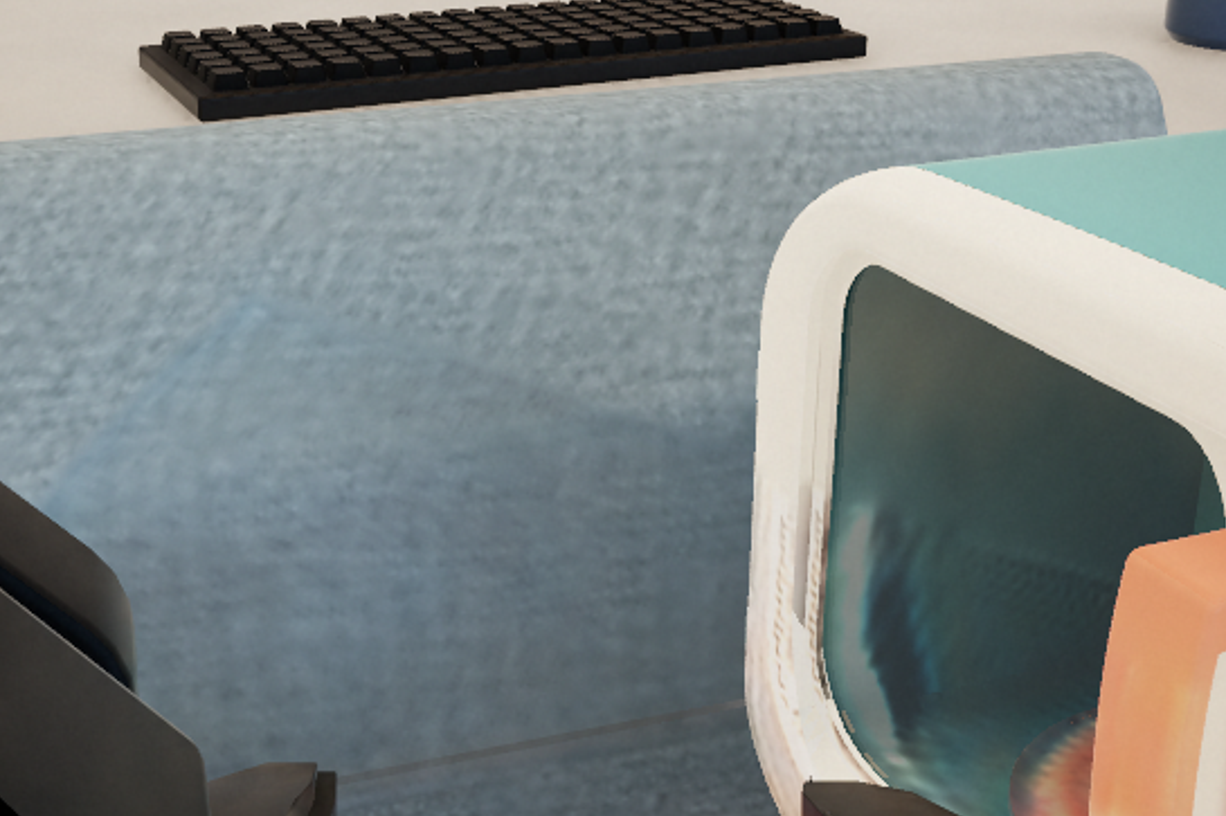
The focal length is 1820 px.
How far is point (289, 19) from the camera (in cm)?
107.0
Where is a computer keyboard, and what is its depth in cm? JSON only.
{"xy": [399, 64], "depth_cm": 87.5}
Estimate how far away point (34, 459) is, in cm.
40.6
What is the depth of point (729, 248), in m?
0.481
